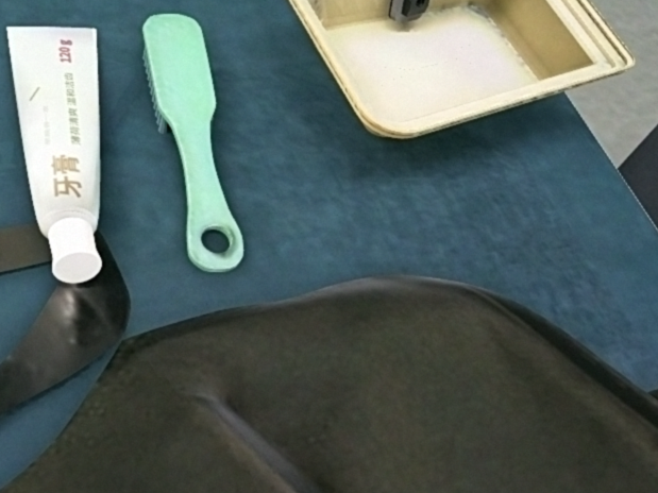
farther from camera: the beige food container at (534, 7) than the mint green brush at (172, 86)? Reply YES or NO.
YES.
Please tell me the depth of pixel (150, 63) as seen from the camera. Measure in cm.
42.2
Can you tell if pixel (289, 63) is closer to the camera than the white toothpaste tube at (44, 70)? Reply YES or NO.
NO.
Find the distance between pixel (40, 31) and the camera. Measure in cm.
43.8
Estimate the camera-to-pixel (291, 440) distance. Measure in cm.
31.4
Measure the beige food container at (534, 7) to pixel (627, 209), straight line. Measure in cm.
13.6
